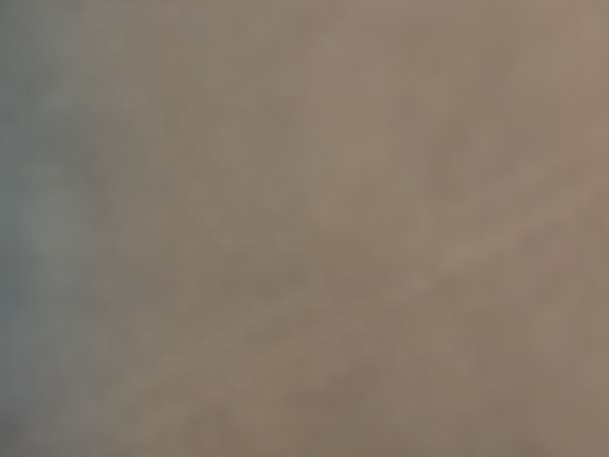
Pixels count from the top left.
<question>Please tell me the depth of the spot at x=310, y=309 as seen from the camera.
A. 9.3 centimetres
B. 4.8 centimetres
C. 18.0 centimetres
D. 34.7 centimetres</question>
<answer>A. 9.3 centimetres</answer>
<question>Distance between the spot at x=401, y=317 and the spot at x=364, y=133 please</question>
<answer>1.6 centimetres</answer>
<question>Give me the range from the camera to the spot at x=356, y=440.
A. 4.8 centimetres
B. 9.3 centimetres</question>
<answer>B. 9.3 centimetres</answer>
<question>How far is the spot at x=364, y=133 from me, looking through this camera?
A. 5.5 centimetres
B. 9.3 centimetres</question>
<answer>B. 9.3 centimetres</answer>
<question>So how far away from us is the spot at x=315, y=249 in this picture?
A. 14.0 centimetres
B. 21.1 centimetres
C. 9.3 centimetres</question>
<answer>C. 9.3 centimetres</answer>
